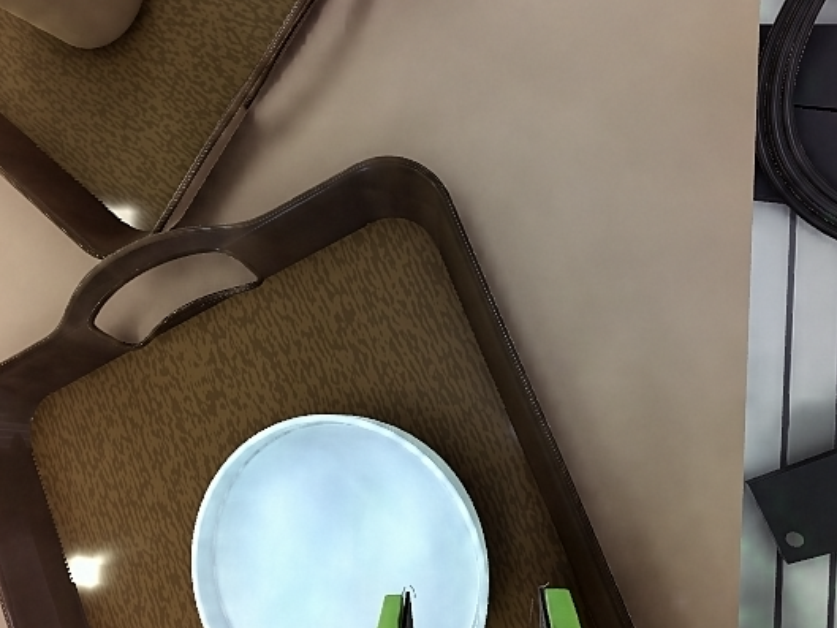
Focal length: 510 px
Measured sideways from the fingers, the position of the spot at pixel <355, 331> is 0.05 m left.
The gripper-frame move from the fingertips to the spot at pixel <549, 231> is 0.03 m right, 0.12 m up and 0.09 m forward.
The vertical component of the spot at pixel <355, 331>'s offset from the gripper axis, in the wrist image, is 0.08 m up.
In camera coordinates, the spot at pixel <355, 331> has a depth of 0.24 m.
